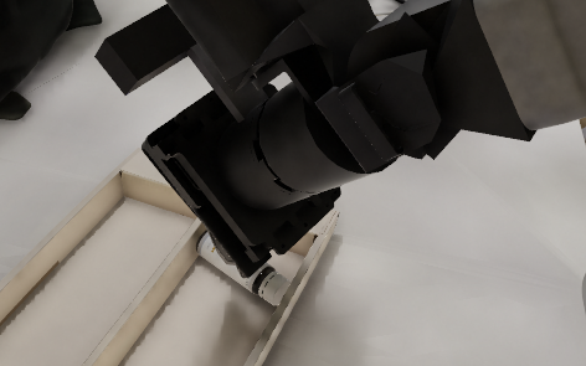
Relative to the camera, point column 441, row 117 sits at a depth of 9.5 inches.
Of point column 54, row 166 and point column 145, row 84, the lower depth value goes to point column 54, row 166.
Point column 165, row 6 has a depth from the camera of 13.6 inches.
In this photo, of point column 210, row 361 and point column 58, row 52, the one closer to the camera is point column 210, row 361.
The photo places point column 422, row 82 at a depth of 9.0 inches.
